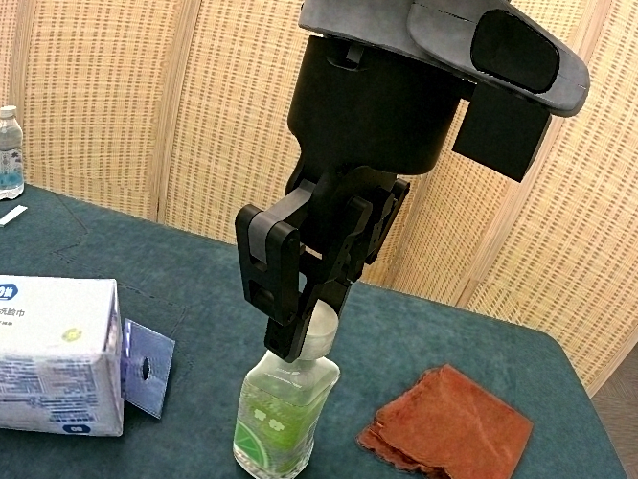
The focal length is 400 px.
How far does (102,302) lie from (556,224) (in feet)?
3.110

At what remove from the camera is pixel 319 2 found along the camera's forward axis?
139mm

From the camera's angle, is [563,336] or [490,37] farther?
[563,336]

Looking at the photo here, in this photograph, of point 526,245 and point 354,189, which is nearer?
point 354,189

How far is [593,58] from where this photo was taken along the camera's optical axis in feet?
2.319

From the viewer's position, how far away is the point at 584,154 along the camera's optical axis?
2.558 feet

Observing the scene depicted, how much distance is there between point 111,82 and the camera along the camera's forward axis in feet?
3.340

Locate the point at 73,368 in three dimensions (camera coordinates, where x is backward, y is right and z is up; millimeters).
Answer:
(-240, -179, -88)

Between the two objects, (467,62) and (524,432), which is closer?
(467,62)

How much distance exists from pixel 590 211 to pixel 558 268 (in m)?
0.170

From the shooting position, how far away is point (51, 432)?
0.259 m

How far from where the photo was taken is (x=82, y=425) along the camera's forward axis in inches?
10.40

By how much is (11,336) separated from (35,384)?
4.0 centimetres

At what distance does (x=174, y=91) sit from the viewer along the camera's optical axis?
113.0 centimetres

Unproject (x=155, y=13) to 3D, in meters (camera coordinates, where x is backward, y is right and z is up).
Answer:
(-0.974, -0.480, 0.659)

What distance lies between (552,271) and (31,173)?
151.5 centimetres

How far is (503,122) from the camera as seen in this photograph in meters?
0.112
